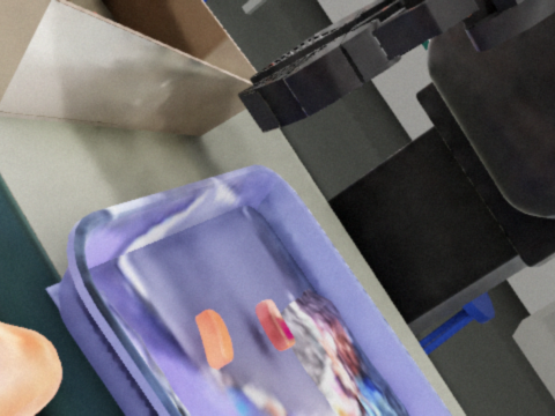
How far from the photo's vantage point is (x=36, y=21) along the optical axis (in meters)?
0.428

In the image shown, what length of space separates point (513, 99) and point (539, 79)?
0.074 feet

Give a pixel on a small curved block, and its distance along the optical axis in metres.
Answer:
(274, 331), 0.526 metres

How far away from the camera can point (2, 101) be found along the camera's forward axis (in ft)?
1.465

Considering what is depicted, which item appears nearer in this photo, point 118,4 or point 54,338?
point 54,338

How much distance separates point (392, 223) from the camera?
33.00 inches

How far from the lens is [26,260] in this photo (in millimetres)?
401

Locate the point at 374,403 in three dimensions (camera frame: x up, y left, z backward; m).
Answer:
(-0.137, -0.068, -0.600)

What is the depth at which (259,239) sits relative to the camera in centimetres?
62.7

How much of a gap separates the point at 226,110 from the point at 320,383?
8.23 inches

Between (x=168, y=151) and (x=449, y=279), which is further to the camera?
(x=449, y=279)

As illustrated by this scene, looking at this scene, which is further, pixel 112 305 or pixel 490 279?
pixel 490 279

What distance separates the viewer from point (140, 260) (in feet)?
1.561

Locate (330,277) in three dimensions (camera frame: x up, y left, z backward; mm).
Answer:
(-53, -40, -652)

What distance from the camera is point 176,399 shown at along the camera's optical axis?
415 mm

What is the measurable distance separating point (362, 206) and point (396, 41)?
417mm

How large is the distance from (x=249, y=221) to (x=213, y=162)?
0.182 ft

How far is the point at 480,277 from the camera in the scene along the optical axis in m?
0.807
